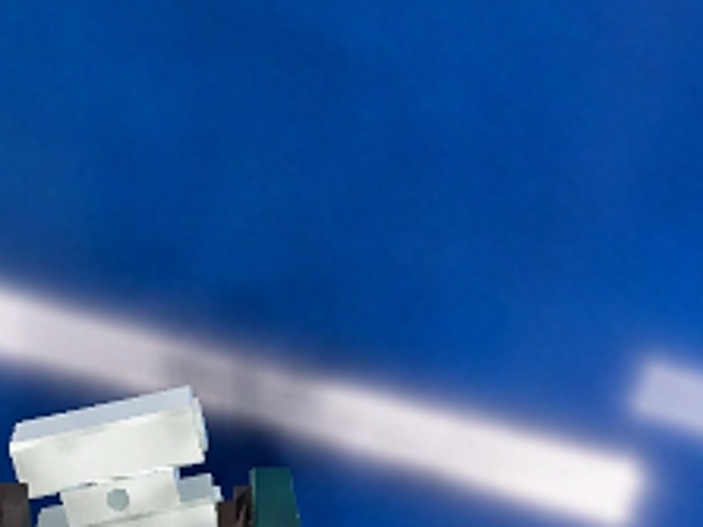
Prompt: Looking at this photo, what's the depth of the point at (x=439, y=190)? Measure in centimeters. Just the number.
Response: 16.1

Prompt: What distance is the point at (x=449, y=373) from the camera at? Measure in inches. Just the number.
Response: 6.6

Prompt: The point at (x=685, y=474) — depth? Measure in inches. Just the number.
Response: 6.9

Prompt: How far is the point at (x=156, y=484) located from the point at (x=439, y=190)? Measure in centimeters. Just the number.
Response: 5.0

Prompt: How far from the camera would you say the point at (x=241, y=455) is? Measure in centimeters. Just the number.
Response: 16.6

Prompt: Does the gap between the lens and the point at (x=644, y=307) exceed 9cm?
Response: yes

